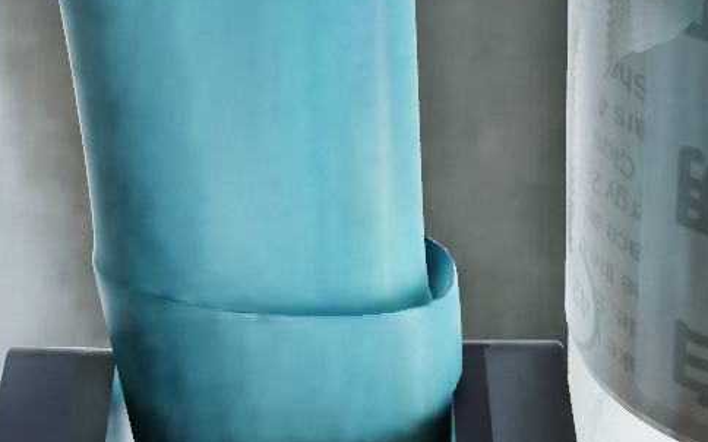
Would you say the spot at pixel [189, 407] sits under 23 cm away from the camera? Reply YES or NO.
YES.
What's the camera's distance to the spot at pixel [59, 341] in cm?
About 15.4 cm.
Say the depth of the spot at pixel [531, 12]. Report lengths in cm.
13.6 cm or so.
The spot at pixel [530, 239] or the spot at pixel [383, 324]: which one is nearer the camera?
The closer one is the spot at pixel [383, 324].
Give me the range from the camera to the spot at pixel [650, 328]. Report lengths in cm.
About 11.2 cm.
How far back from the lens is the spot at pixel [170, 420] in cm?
I'd estimate 10.2 cm.
